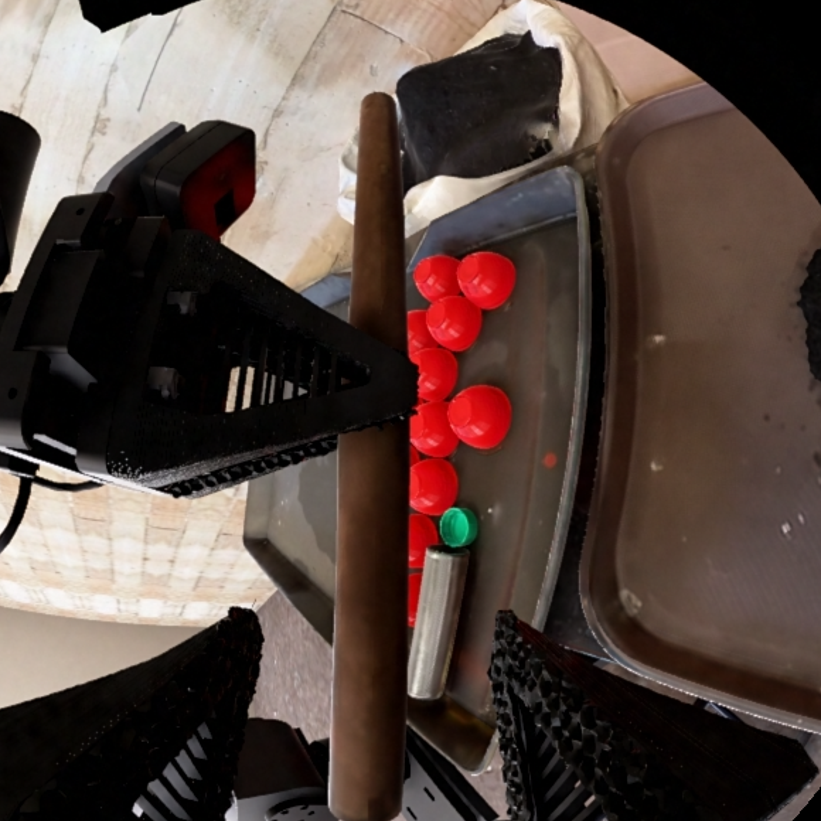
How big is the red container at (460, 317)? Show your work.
Real size: about 4.0 cm
Edges: (453, 295), (453, 351)
Size in pixels = 351 - 295 = 56 px
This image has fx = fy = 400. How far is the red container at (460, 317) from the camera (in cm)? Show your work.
Distance = focal length * real size / size in pixels = 400 * 4.0 / 56 = 28.6 cm
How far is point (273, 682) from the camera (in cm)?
158.8
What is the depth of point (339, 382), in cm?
13.2
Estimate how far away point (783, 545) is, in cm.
9.3
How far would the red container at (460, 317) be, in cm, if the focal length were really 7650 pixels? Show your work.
Distance = focal length * real size / size in pixels = 7650 * 4.0 / 56 = 546.4 cm
